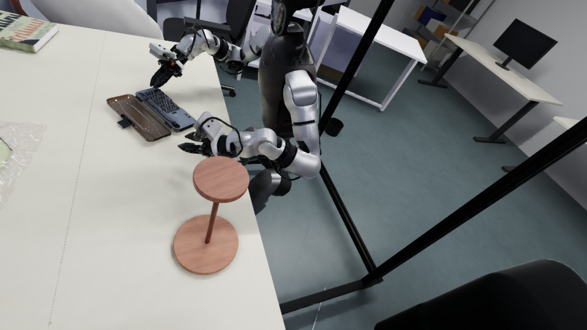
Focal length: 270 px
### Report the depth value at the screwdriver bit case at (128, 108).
~80.5 cm.

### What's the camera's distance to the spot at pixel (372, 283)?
~142.5 cm.

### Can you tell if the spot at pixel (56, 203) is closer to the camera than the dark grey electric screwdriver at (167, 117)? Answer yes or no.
Yes.

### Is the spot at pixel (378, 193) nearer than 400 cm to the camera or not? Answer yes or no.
Yes.

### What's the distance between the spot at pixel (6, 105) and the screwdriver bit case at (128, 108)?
~26.9 cm.

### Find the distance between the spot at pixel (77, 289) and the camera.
~48.7 cm.

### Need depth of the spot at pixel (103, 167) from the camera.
~66.1 cm.

